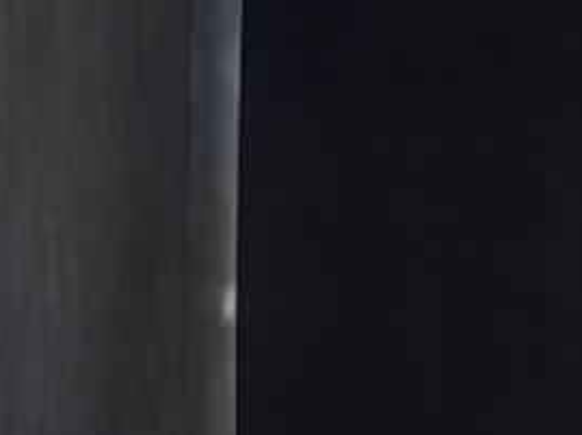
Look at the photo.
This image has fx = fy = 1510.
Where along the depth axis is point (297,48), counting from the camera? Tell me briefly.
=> Estimated at 36.2 cm.
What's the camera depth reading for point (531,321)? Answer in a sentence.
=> It's 31.1 cm away.
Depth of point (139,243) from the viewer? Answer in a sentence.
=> The camera is 36.6 cm from point (139,243).
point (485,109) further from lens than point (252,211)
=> no
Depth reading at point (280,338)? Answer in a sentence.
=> It's 37.4 cm away.
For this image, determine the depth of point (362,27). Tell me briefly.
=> 34.4 cm, roughly.
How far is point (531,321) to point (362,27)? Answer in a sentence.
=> They're about 7.9 cm apart.
